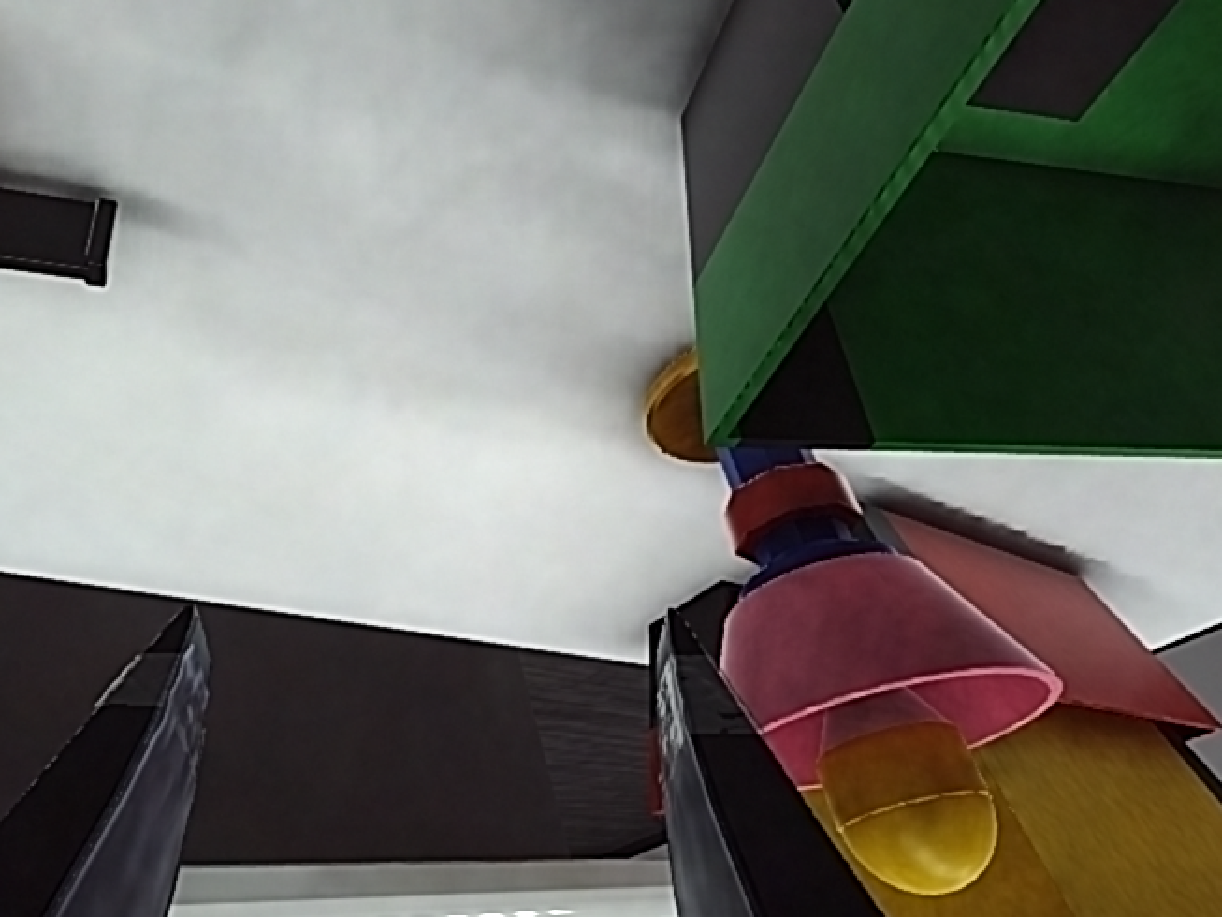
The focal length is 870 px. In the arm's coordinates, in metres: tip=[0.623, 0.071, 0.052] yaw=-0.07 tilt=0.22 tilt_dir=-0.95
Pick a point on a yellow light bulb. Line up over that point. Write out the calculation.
Yellow light bulb: at (871, 783)
Where the gripper would land: (384, 194)
Offset right in the picture ≈ 0.077 m
Offset up in the picture ≈ -0.063 m
Picture right, in the arm's axes = (cos(yaw), sin(yaw)) = (cos(-0.07), sin(-0.07)) = (0.998, -0.070)
Picture up, in the arm's axes = (-sin(yaw), cos(yaw)) = (0.070, 0.998)
Move = offset right * picture right + offset up * picture up = 0.077 * (0.998, -0.070) + (-0.063) * (0.070, 0.998) = (0.072, -0.068) m
New position = tip + move = (0.623, 0.071) + (0.072, -0.068) = (0.695, 0.003) m
Length of the move = sqrt(0.072^2 + (-0.068)^2) = 0.099 m
Lined up to begin with (within 0.02 m)? 0.099 >= 0.02, so no
